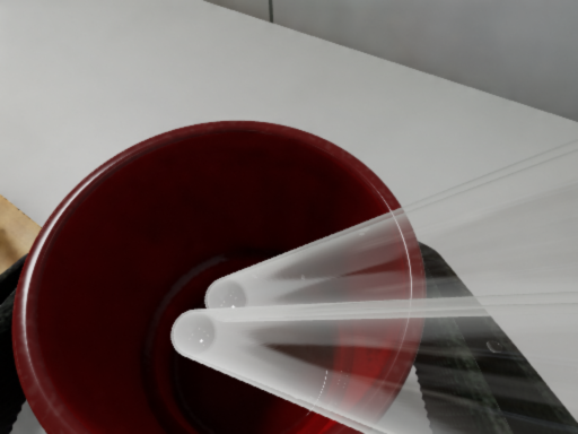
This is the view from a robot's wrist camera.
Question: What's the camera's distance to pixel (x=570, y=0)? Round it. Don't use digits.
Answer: eight inches

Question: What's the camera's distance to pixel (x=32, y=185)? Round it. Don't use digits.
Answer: nine inches

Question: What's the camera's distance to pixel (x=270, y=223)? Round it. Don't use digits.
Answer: five inches

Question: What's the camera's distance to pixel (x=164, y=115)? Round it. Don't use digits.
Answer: ten inches

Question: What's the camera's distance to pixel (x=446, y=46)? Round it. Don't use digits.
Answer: eleven inches

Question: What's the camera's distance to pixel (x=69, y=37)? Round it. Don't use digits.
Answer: twelve inches

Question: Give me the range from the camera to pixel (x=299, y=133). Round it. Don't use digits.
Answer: four inches

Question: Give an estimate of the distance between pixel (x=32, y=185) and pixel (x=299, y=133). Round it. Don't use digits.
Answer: eight inches

